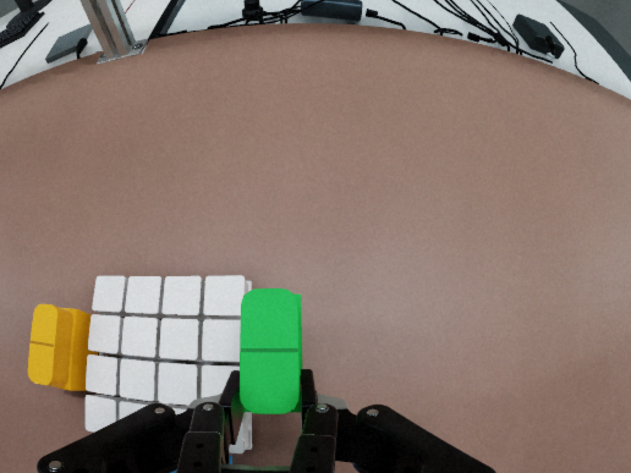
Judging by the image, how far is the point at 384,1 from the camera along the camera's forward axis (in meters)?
0.490

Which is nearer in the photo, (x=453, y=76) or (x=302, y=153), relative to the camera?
(x=302, y=153)

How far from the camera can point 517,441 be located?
19.8cm

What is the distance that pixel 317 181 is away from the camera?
0.943 ft

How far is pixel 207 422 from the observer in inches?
3.72

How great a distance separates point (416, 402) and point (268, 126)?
11.31 inches

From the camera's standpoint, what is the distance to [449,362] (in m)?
0.227

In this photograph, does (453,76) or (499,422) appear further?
(453,76)

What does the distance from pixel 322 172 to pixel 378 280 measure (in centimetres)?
11.1

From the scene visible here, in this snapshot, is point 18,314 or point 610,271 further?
point 610,271

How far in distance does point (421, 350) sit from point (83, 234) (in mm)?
320

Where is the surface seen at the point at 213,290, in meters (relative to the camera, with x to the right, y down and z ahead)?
(-0.071, 0.038, 0.214)

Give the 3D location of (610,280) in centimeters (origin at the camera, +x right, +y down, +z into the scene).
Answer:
(35.5, 4.7, 26.6)

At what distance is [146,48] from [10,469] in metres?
0.570

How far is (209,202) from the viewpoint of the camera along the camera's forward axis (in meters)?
0.273

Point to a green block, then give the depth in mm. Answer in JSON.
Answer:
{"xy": [276, 336], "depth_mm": 140}

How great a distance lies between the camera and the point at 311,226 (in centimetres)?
26.8

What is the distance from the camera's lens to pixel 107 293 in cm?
20.6
